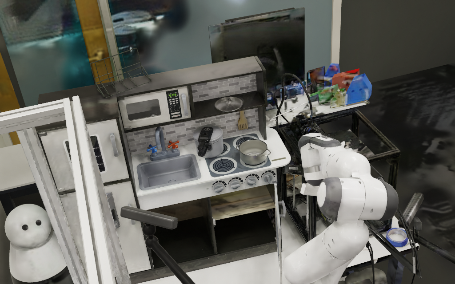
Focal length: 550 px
- Let me know the depth of the microwave door @ column 149, row 112.
- 2.21 meters
- Determine whether the silver metal pot @ column 257, row 151 is narrower than 0.26 meters. Return a boolean.
- true
- If I'm looking through this camera, how far away is the yellowish package @ column 338, row 101?
- 2.69 meters
- Checking: how far is the silver metal pot @ column 257, row 151 from my camera right now?
- 2.38 meters
